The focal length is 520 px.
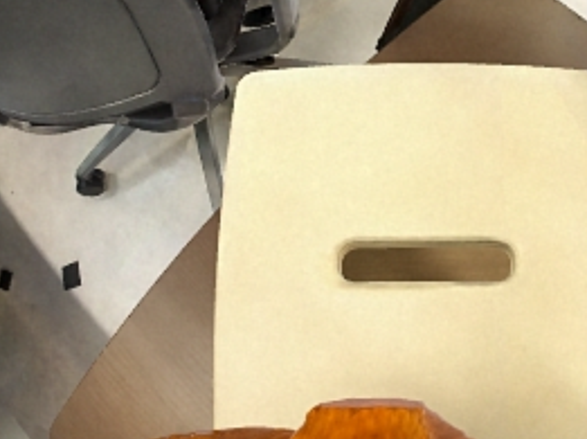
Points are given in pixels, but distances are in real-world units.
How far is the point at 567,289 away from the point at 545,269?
1.0cm

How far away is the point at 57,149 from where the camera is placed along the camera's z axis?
1293 mm

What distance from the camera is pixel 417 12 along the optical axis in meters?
0.37

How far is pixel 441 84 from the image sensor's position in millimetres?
182

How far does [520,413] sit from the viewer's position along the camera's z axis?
0.14m

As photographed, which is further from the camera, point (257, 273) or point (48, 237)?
point (48, 237)

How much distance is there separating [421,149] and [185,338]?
18.7 centimetres

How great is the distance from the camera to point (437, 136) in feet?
0.58

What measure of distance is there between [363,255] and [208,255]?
0.09 meters

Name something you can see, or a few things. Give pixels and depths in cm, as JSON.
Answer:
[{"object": "grey chair", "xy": [75, 41], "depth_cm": 55.6}]

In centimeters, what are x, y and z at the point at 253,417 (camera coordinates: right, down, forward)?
(-1.6, 6.5, 16.6)

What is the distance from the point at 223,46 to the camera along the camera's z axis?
0.71m

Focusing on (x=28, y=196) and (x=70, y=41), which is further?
(x=28, y=196)

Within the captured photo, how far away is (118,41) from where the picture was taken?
0.57 metres

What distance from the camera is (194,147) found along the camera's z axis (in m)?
1.18

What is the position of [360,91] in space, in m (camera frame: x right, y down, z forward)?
(0.023, -0.048, 0.189)

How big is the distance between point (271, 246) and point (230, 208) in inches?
0.85
